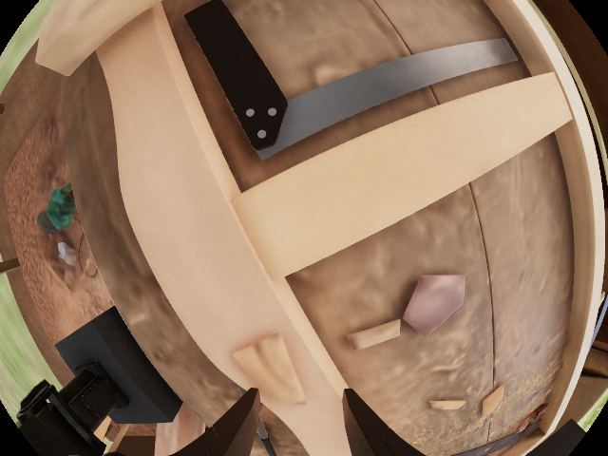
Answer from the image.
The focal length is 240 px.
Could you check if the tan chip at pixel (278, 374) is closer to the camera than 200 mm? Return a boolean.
true
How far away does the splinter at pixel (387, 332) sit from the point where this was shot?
148 mm
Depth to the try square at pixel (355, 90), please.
128 mm
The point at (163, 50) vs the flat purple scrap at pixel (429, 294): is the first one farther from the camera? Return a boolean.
false
